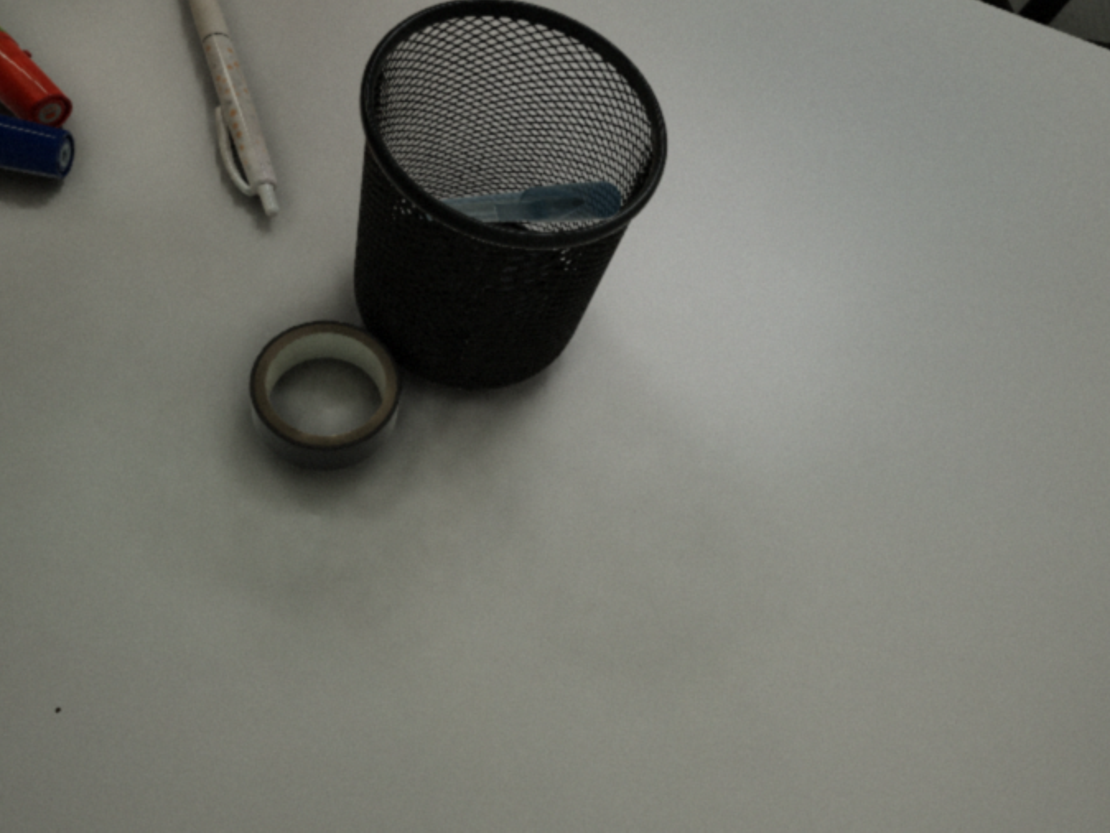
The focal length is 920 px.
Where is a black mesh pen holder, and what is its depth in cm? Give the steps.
Pixel: (506, 330)
Endpoints: (505, 386), (516, 0)
Apparent size = sqrt((516 - 505)**2 + (386 - 0)**2) = 386 px
Physical size ~ 12.6 cm
Distance from the camera = focal length * physical size / apparent size = 920 * 12.6 / 386 = 30.0 cm
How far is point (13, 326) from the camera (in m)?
0.30
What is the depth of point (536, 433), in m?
0.33
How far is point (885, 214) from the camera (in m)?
0.43
